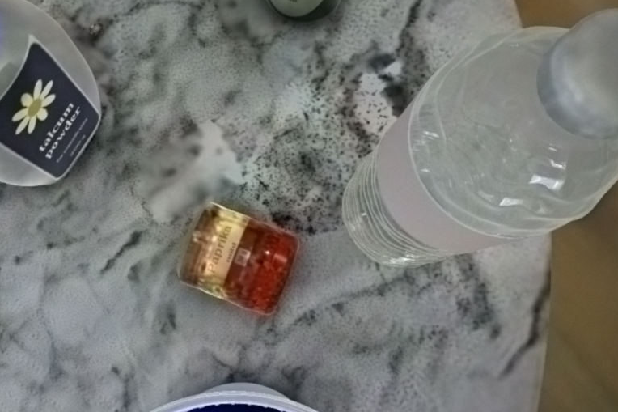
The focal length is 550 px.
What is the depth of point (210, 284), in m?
0.273
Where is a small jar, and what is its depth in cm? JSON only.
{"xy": [239, 246], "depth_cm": 26.8}
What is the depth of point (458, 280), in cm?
31.0
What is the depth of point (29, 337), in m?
0.305
